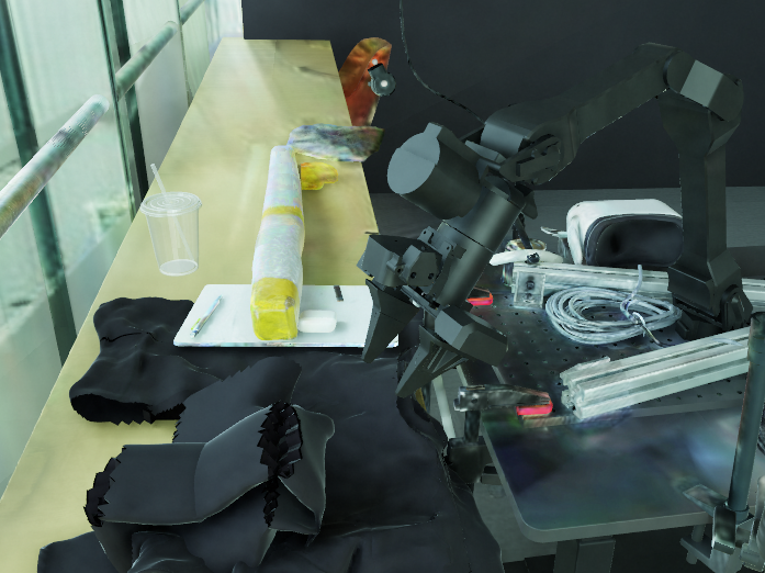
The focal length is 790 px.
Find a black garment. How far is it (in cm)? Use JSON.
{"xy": [262, 531], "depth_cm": 66.7}
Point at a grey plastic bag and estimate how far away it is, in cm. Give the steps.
Position in the image: (319, 135)
Endpoints: (288, 139), (379, 145)
Span in pixels = sqrt((379 - 288)^2 + (145 - 139)^2) = 91 px
True span: about 22.8 cm
Depth = focal length * true span / span in pixels = 790 * 22.8 / 91 = 197.9 cm
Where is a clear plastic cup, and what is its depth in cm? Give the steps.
Position in the image: (166, 242)
Endpoints: (152, 246), (199, 243)
Span in pixels = sqrt((199 - 152)^2 + (246 - 243)^2) = 47 px
True span: about 7.3 cm
Depth = focal length * true span / span in pixels = 790 * 7.3 / 47 = 122.7 cm
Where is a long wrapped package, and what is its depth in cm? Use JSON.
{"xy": [279, 269], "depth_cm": 112.6}
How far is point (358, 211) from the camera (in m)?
1.577
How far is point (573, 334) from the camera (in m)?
1.024
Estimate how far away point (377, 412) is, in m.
0.904
